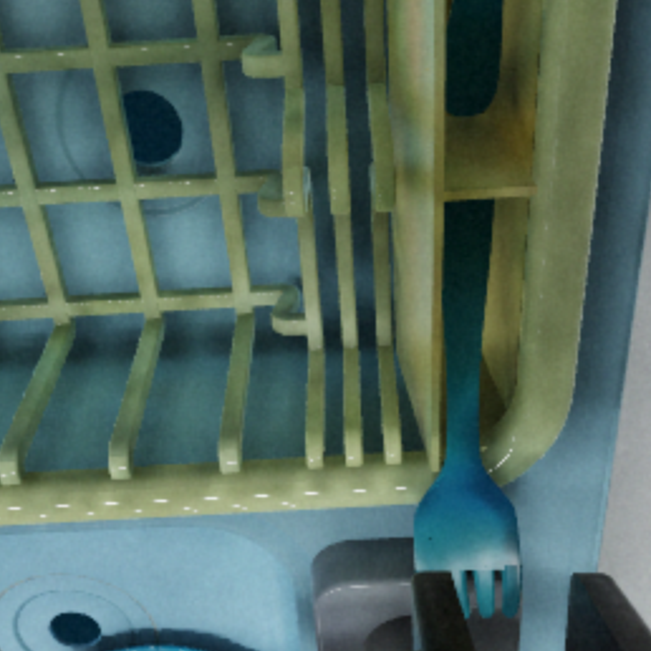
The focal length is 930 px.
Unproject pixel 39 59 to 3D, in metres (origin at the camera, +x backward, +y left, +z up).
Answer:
(-0.221, 0.064, 0.058)

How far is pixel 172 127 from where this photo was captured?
0.272 meters

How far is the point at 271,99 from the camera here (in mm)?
231

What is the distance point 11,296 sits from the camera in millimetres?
256

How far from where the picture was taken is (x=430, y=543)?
199 mm

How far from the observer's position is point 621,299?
19.1cm

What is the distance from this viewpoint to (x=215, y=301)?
9.83 inches

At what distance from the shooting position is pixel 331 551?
0.219 meters

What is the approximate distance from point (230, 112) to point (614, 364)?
0.108m

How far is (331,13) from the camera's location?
7.83 inches

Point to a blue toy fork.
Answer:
(473,518)

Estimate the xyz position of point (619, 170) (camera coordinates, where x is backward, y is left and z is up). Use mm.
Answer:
(-177, -55, 28)
